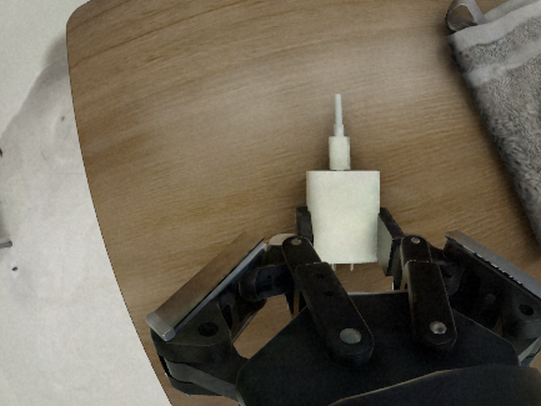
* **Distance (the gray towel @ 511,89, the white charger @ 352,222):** 14.8 centimeters.
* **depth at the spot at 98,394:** 96.6 centimeters.
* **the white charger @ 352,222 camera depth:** 15.5 centimeters.
